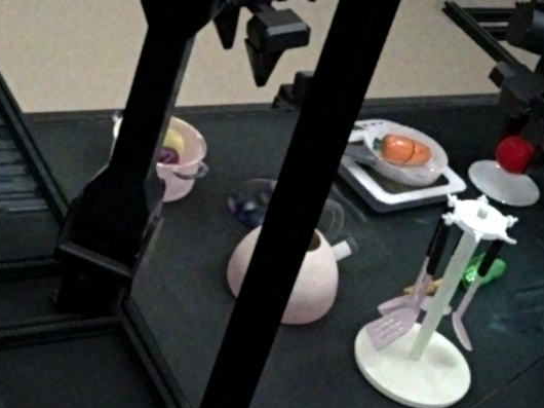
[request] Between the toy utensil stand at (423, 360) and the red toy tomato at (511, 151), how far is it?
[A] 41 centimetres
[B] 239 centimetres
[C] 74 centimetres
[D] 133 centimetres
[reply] A
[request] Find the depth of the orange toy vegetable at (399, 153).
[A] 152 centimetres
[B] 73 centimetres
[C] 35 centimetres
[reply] A
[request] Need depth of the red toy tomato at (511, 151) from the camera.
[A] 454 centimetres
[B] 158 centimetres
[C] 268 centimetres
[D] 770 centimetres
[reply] B
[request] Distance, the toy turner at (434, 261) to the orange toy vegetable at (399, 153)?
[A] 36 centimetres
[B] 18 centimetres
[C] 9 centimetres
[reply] A
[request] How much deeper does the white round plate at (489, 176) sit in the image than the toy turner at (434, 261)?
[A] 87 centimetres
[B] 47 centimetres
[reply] B
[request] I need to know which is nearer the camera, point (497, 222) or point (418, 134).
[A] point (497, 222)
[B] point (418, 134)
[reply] A
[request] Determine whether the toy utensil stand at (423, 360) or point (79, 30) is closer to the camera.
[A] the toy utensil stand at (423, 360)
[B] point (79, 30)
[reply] A
